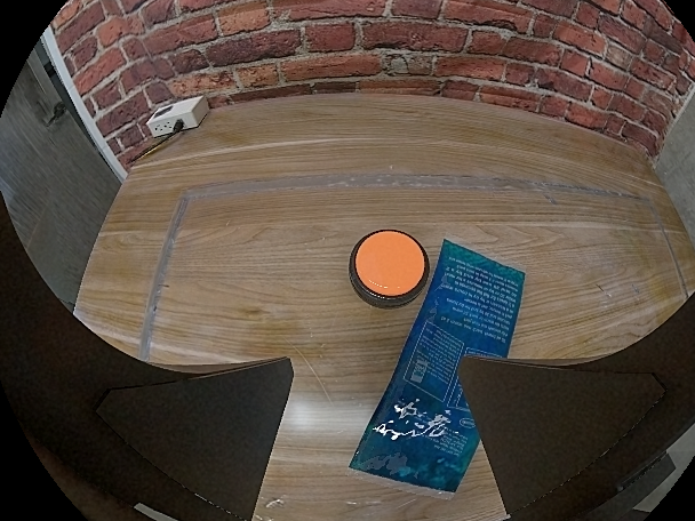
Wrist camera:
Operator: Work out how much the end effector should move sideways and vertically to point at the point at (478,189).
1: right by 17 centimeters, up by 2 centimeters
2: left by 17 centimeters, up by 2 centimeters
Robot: 1
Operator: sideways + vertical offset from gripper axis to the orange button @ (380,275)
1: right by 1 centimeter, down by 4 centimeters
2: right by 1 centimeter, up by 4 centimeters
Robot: 1
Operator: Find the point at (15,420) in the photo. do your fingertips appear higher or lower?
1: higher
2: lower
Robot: 1
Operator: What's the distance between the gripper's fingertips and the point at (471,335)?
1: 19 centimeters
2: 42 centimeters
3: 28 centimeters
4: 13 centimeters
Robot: 1
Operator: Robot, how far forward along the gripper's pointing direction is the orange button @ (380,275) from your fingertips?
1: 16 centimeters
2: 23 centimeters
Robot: 1
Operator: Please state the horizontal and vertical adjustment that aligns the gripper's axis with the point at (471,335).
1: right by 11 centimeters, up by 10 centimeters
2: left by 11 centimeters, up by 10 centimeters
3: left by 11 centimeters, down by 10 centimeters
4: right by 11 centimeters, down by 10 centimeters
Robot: 4
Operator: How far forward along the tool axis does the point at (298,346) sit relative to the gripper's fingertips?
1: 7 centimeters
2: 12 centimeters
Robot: 2
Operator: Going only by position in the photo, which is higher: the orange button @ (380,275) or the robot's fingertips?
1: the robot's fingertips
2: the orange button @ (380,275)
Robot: 2
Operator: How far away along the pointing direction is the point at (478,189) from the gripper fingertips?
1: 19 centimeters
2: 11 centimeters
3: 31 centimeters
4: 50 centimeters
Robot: 3
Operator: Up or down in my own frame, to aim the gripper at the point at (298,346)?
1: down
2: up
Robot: 1
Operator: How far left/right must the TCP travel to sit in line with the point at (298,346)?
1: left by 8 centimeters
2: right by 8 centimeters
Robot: 1
